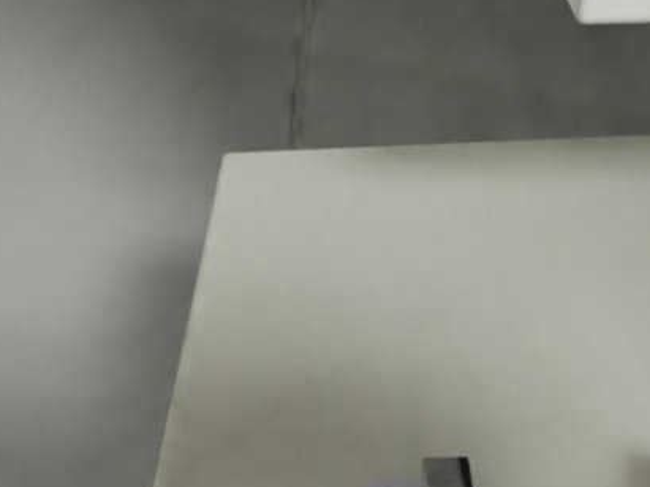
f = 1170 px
viewer distance to point column 307, row 413:
20.4 centimeters.
line length point column 298, row 181 to point column 555, row 312:
7.6 centimeters.
point column 196, row 241 compared to point column 298, row 181, nearer:
Point column 298, row 181.
depth to point column 555, row 312:
22.4 centimeters.
